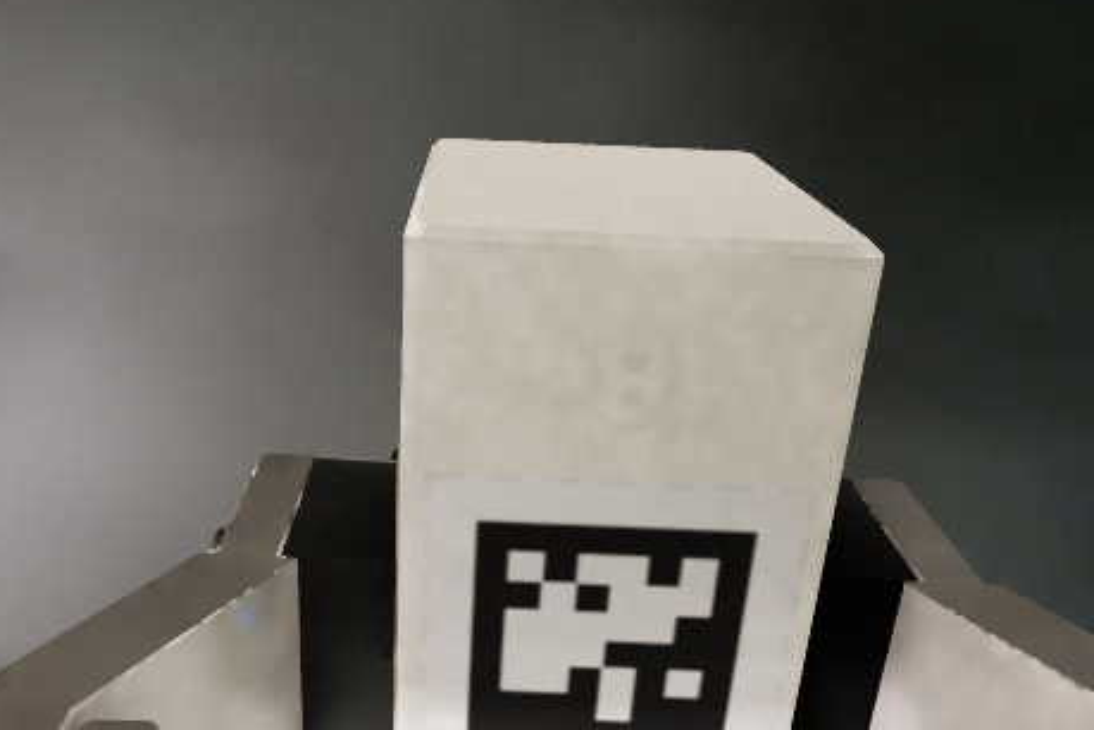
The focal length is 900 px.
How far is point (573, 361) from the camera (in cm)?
5.8
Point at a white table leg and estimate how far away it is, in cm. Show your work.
Position in the image: (647, 490)
Endpoints: (400, 433), (845, 446)
Size in the image = sqrt((845 - 400)^2 + (446 - 433)^2) = 445 px
Real size ≈ 3.0 cm
Depth = focal length * real size / size in the image = 900 * 3.0 / 445 = 6.1 cm
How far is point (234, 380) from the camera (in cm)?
15.2
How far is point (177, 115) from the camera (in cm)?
13.7
